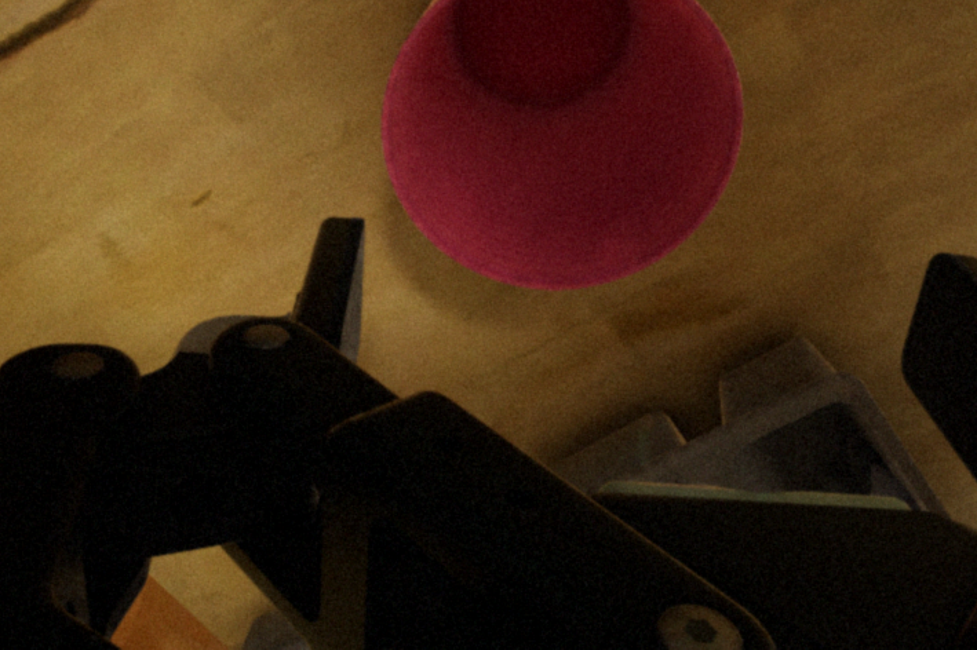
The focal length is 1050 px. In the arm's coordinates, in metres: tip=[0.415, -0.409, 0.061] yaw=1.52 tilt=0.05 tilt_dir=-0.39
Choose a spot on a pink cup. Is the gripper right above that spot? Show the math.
Pink cup: pixel (531, 165)
Where the gripper would land: (568, 23)
Gap right in the image ≈ -0.008 m
Gap up in the image ≈ -0.031 m
Image right, in the arm's axes = (cos(yaw), sin(yaw)) = (cos(1.52), sin(1.52)) = (0.051, 0.999)
Image up, in the arm's axes = (-sin(yaw), cos(yaw)) = (-0.999, 0.051)
Move = gap right * image right + gap up * image up = -0.008 * (0.051, 0.999) + (-0.031) * (-0.999, 0.051) = (0.031, -0.010) m
Goal = tip + move = (0.415, -0.409) + (0.031, -0.010) = (0.446, -0.419) m
Length of the move = sqrt(0.031^2 + (-0.010)^2) = 0.033 m
Lined up (within 0.02 m)? 0.033 >= 0.02, so no
